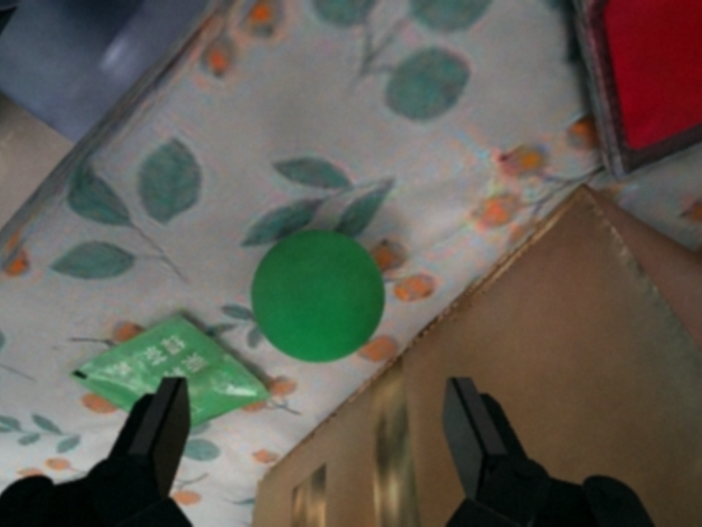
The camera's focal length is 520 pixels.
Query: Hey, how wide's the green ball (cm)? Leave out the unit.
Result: 6.0
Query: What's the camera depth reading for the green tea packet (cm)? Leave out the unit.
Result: 33.5
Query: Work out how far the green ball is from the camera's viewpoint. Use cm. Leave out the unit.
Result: 21.3
